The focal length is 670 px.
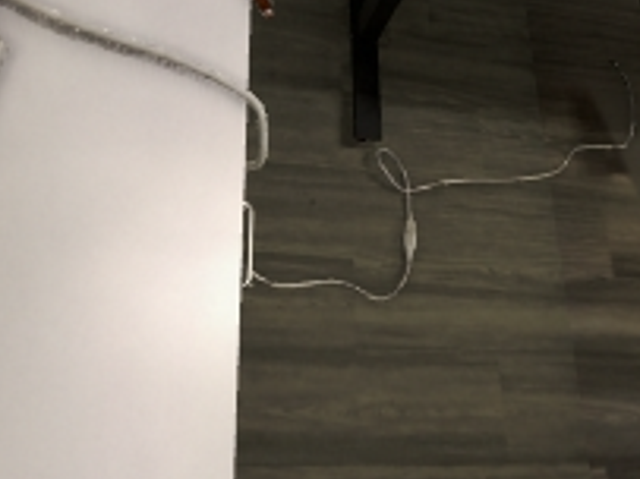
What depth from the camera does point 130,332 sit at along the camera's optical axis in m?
0.593

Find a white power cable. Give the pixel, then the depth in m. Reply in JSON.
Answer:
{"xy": [411, 231], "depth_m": 1.642}

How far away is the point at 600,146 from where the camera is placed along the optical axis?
1889mm

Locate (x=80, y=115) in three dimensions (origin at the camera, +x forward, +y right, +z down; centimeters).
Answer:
(63.7, -23.2, -12.2)

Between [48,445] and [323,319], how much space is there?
1021 mm

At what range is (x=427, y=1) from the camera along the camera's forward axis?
1897mm

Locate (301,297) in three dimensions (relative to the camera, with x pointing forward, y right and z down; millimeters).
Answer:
(1550, -44, 130)

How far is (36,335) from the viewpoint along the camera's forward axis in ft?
1.880

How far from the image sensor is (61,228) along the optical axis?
60.3 centimetres

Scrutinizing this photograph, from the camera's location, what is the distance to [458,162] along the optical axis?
69.48 inches

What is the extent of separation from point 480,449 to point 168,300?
115.2 cm

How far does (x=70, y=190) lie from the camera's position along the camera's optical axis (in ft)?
2.016

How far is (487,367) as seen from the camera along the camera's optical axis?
161.9cm
